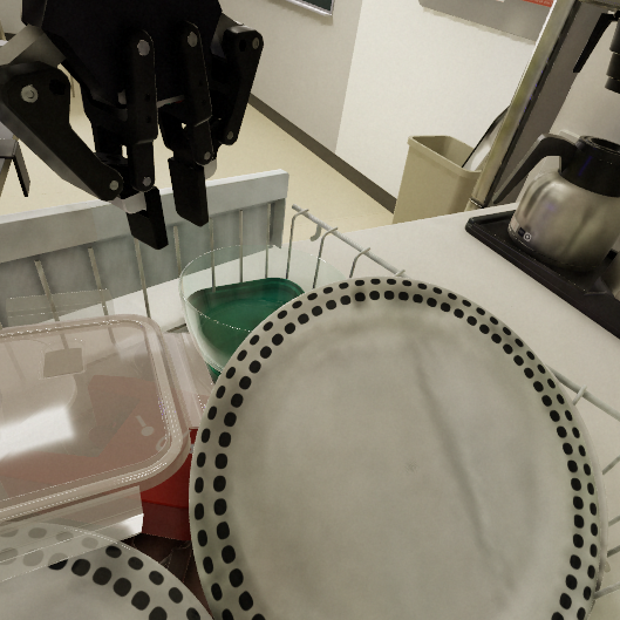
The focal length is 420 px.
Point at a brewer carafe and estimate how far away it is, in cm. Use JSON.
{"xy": [578, 191], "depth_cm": 60.9}
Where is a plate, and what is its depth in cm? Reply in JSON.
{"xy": [600, 482], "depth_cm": 28.9}
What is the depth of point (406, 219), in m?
2.155
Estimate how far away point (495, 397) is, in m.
0.303
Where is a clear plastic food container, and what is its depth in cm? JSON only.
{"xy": [49, 486], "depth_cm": 20.7}
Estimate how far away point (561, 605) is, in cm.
24.9
